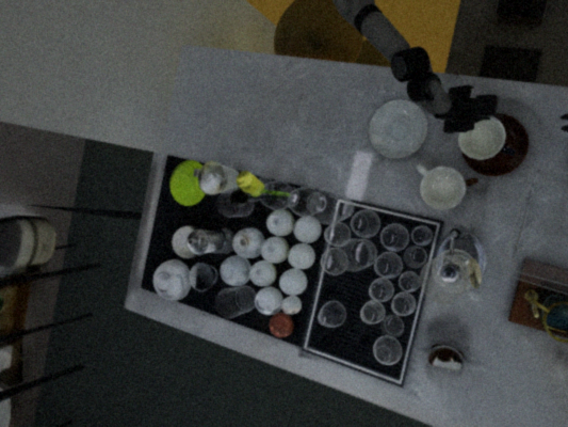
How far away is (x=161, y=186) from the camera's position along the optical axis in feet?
5.456

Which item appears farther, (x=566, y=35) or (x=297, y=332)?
(x=566, y=35)

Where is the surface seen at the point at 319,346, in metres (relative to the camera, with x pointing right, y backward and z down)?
(0.099, -1.421, 0.376)

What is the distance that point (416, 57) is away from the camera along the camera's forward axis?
1021mm

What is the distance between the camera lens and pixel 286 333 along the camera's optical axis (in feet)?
4.658

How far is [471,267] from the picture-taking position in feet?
3.338

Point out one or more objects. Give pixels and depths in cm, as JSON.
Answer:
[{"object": "glass", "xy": [385, 348], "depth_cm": 128.6}, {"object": "sponge brush", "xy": [252, 180], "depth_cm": 126.3}]

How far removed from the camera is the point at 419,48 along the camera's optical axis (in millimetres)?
1037

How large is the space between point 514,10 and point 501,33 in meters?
0.112

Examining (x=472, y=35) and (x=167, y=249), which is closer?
(x=167, y=249)

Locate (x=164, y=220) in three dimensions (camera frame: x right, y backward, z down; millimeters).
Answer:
(-389, -1655, 23)

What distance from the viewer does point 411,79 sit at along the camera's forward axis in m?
1.048

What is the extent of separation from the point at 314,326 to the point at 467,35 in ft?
4.243

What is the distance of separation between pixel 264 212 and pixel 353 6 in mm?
634

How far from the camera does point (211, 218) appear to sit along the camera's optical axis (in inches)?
62.19

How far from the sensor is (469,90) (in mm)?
1086

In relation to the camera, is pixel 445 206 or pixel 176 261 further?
pixel 176 261

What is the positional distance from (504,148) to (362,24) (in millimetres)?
428
